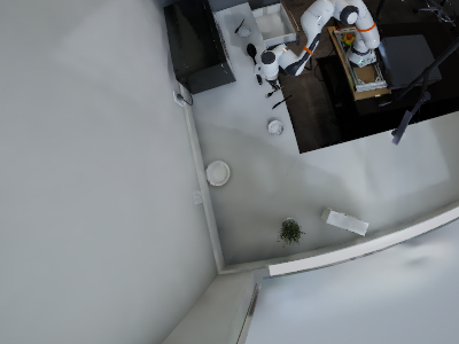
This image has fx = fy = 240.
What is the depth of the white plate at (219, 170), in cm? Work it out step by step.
Real size ≈ 15.5 cm
Edges: (217, 160), (217, 185)
Apparent size = 185 − 160 = 25 px
Depth = focal length × real size ÷ apparent size = 240 × 15.5 ÷ 25 = 148.8 cm
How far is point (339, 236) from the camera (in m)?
1.248
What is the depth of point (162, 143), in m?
1.088
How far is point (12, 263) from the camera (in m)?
0.316
